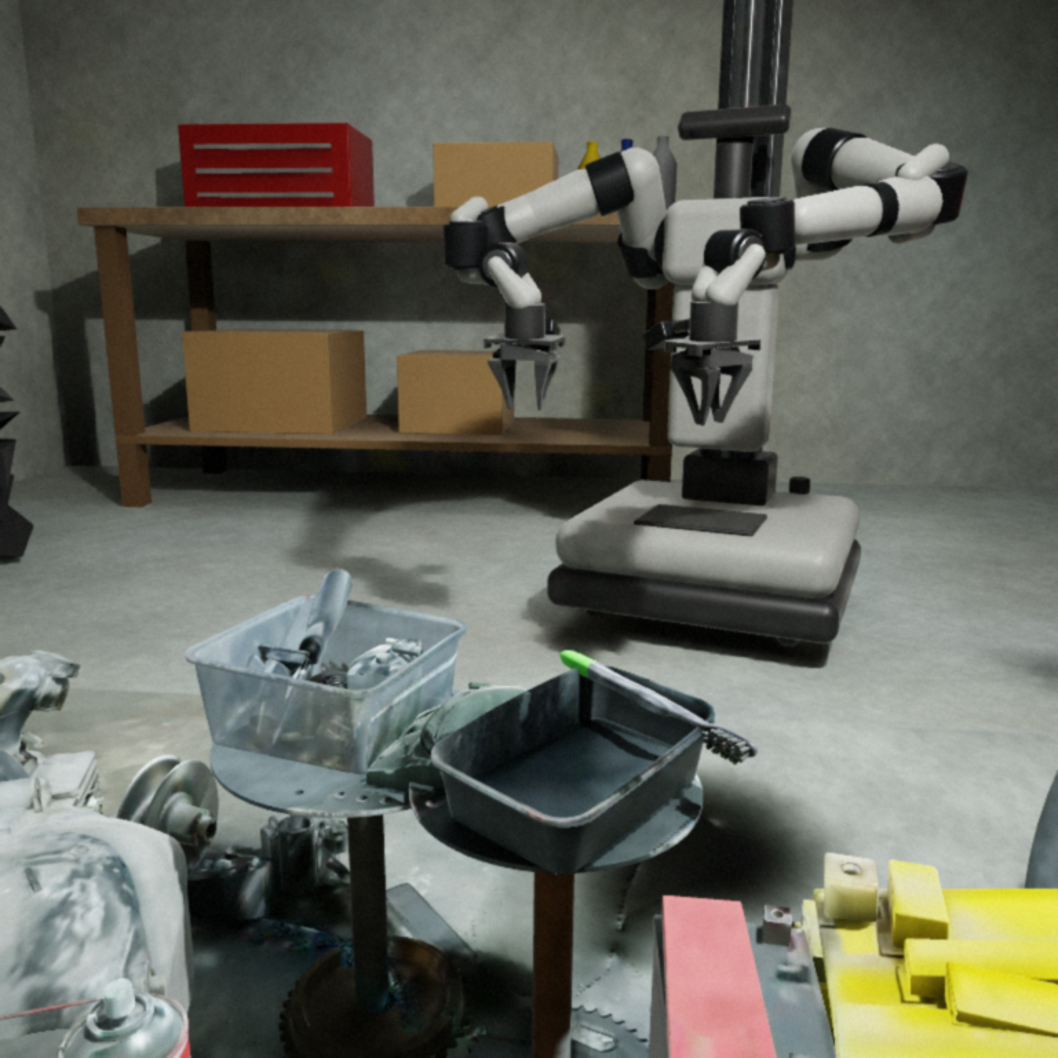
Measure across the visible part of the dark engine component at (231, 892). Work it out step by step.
Physical size ≈ 5.5 cm
Edges: (228, 859), (234, 921)
Size in the image = √((234 − 228)² + (921 − 859)²) = 62 px
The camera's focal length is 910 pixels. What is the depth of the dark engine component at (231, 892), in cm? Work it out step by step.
Depth = focal length × physical size / size in the image = 910 × 5.5 / 62 = 80.7 cm
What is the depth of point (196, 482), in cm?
294.8
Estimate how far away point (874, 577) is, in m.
1.964
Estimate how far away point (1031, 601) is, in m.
1.814
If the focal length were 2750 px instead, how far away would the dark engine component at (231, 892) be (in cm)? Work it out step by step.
Depth = focal length × physical size / size in the image = 2750 × 5.5 / 62 = 244.0 cm
